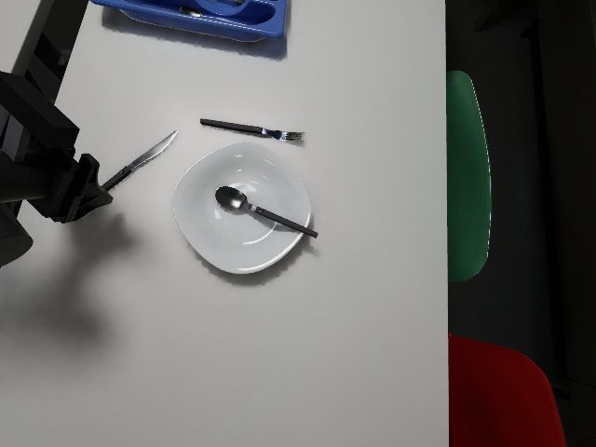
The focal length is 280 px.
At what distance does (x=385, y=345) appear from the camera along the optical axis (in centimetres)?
49.5

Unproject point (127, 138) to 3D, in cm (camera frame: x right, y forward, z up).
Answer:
(-30.3, 49.8, 15.1)

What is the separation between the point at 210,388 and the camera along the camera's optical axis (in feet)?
1.445

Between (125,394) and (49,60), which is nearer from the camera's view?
(125,394)

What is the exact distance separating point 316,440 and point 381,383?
0.139 metres

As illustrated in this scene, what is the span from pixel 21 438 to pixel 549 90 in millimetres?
2164

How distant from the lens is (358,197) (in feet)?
1.783

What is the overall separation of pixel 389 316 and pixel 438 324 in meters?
0.095

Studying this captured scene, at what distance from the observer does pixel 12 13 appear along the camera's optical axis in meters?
0.492

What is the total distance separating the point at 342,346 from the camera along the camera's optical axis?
1.586 feet

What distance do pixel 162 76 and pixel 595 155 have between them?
5.332 ft

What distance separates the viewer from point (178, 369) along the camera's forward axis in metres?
0.439

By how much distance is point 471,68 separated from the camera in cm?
161.1

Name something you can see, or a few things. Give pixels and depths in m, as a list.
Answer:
- fork (247, 128): 0.524 m
- black handled spoon (229, 201): 0.496 m
- white square bowl (257, 235): 0.495 m
- knife (145, 155): 0.492 m

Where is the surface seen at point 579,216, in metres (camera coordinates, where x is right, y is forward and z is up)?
(1.198, 1.197, 0.030)

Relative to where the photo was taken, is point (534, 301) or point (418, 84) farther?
point (534, 301)

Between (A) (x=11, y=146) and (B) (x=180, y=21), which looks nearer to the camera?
(A) (x=11, y=146)

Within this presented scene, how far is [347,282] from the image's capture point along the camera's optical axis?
1.665ft
